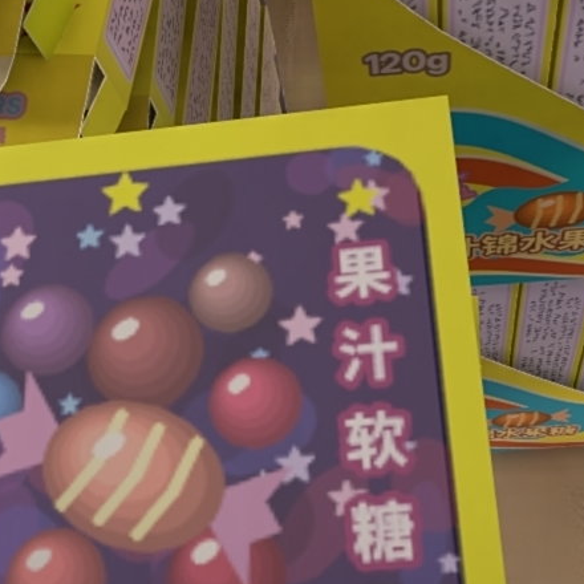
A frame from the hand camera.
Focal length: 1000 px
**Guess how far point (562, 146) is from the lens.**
about 27.6 centimeters

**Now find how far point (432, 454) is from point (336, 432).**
about 1.3 centimeters

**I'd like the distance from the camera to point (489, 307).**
about 35.8 centimeters

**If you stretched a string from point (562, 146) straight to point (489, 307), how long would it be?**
about 9.3 centimeters

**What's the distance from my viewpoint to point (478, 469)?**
about 13.4 centimeters

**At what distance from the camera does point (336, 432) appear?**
about 13.8 centimeters

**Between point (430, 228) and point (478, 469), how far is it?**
about 3.6 centimeters

